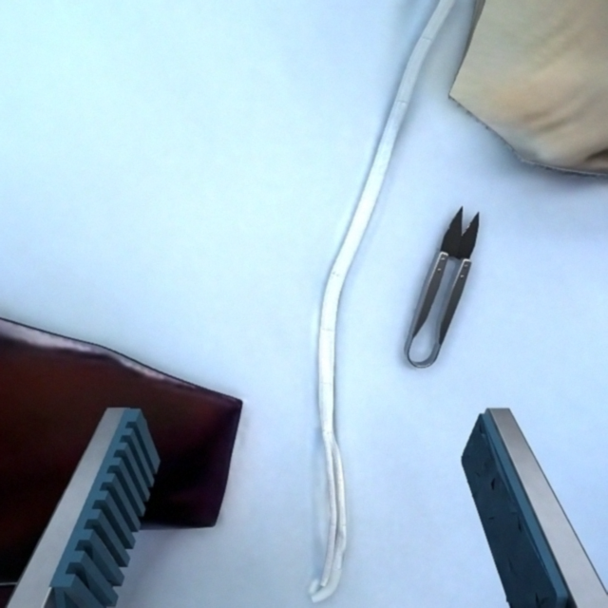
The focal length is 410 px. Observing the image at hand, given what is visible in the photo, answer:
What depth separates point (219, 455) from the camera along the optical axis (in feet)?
0.929

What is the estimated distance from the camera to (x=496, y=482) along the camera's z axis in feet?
0.320

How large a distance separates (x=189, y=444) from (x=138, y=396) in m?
0.047

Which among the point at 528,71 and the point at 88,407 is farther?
the point at 88,407

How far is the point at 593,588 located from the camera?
0.074 m

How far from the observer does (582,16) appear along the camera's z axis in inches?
8.14

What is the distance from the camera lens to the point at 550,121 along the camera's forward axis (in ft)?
0.762

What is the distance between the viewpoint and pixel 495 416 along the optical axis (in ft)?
0.343

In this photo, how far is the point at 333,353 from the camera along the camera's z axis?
0.887 feet

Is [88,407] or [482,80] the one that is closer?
[482,80]

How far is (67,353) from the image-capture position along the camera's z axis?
26.7 cm

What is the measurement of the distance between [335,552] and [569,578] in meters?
0.260

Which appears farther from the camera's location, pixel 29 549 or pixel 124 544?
pixel 29 549

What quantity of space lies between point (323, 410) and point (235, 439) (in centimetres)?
6.5

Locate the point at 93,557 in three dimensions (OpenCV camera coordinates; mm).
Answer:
(-43, 52, 84)

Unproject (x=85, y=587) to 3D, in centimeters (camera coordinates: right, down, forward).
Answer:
(-4.2, 5.5, 8.0)

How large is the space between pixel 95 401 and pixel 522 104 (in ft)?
1.038

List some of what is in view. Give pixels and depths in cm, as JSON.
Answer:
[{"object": "small thread clippers", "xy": [454, 235], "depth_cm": 25.7}, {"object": "white cord", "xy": [325, 354], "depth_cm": 27.0}]
